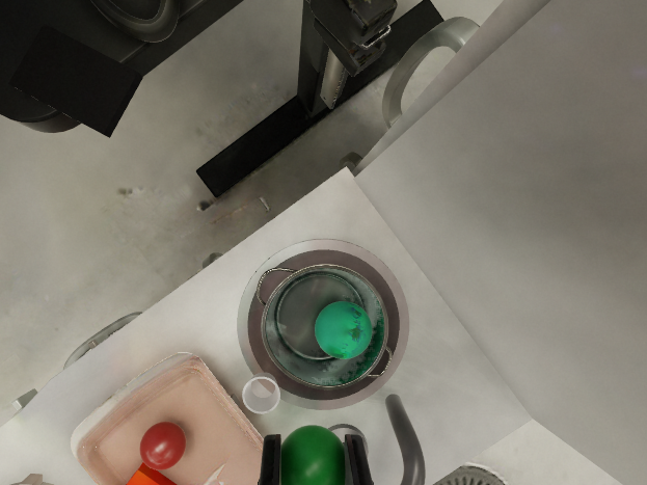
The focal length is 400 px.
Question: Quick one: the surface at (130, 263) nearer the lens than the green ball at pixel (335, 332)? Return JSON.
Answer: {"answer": false}

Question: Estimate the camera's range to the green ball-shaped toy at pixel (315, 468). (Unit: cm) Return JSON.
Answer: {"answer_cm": 13.7}

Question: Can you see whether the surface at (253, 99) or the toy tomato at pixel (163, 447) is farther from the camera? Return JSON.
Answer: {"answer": "surface at (253, 99)"}

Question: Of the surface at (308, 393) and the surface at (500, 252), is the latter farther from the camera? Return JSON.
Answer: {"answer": false}

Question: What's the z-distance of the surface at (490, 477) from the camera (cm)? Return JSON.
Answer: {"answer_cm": 92.0}

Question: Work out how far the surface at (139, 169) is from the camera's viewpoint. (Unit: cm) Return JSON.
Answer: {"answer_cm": 84.8}

